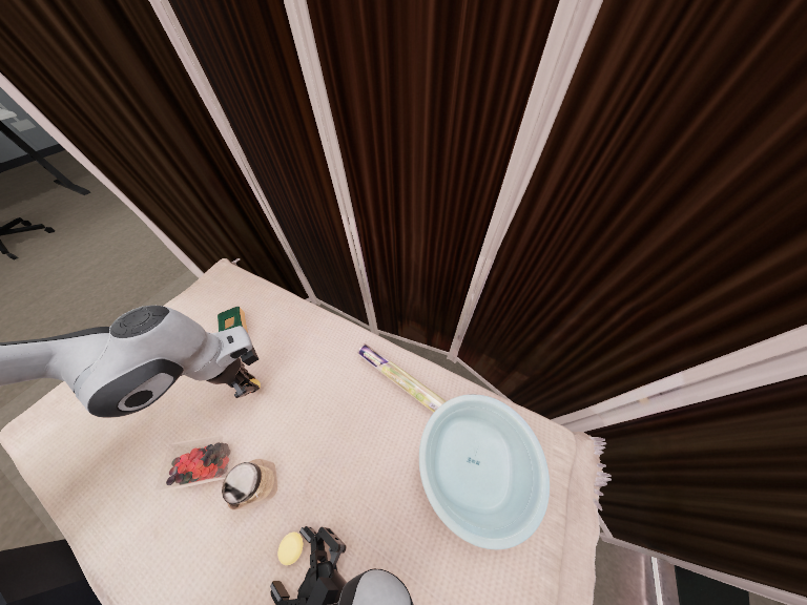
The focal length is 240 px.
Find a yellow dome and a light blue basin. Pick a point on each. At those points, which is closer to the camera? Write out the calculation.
Yellow dome: at (286, 547), depth ≈ 47.8 cm
Light blue basin: at (476, 491), depth ≈ 53.0 cm
Comparison: 47.8 < 53.0
Closer: yellow dome
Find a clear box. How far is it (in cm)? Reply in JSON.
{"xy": [225, 467], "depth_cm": 55.3}
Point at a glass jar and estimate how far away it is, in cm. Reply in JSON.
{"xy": [269, 480], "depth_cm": 51.8}
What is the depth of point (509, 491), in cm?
52.7
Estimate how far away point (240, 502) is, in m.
0.465
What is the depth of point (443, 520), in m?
0.436
